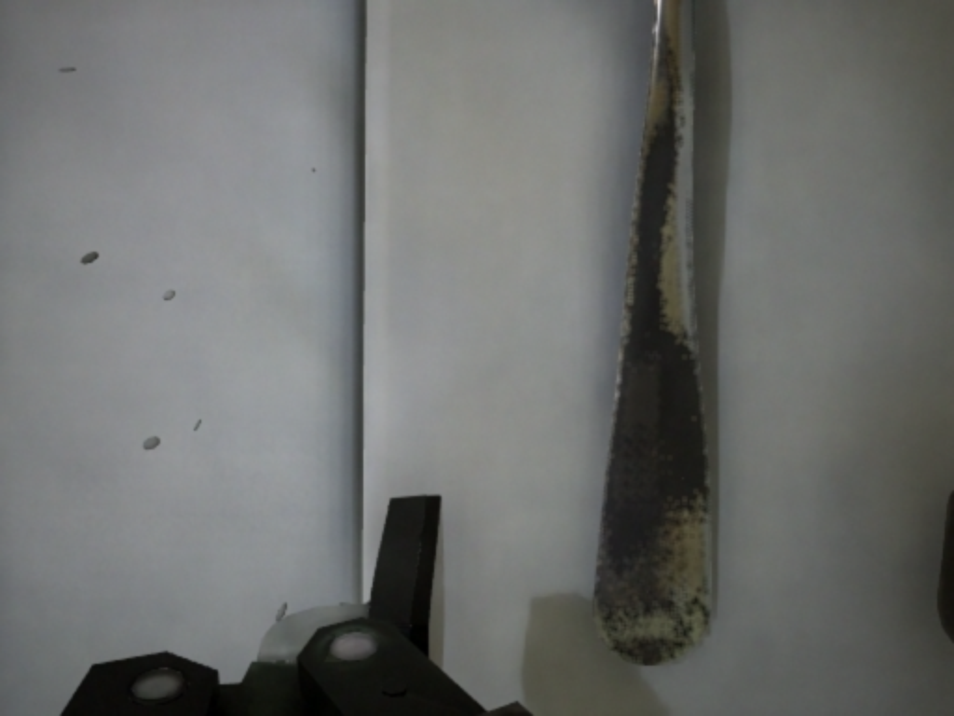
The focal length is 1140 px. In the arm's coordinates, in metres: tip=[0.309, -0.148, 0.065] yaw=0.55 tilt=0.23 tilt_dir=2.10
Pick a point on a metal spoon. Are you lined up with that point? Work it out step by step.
Metal spoon: pixel (647, 511)
Going straight down, the gripper lands at: (663, 510)
Gap right in the image ≈ -0.002 m
Gap up in the image ≈ 0.000 m
Image right, in the arm's axes = (cos(yaw), sin(yaw)) = (cos(0.55), sin(0.55)) = (0.853, 0.523)
Image up, in the arm's axes = (-sin(yaw), cos(yaw)) = (-0.523, 0.853)
Move = gap right × image right + gap up × image up = -0.002 × (0.853, 0.523) + 0.000 × (-0.523, 0.853) = (-0.002, -0.001) m
Target = tip + move = (0.309, -0.148) + (-0.002, -0.001) = (0.307, -0.149) m
Length of the move = √((-0.002)² + (-0.001)²) = 0.002 m
Lined up (within 0.02 m)? 0.002 < 0.02, so yes
